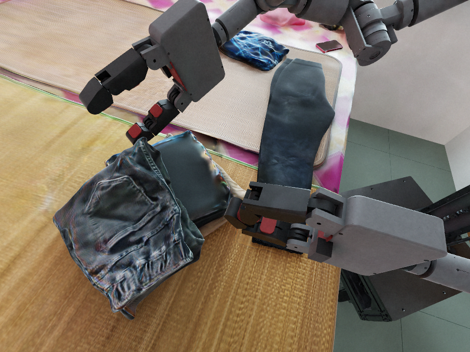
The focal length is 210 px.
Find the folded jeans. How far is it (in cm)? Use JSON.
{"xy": [146, 231], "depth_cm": 43.2}
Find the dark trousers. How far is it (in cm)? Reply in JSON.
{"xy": [289, 116], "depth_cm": 80.8}
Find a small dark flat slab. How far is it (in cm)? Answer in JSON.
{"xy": [323, 46], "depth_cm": 111.4}
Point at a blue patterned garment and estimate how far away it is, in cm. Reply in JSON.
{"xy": [251, 46], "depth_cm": 96.6}
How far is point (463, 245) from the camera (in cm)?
88.2
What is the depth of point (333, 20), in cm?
51.7
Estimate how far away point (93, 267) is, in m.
0.422
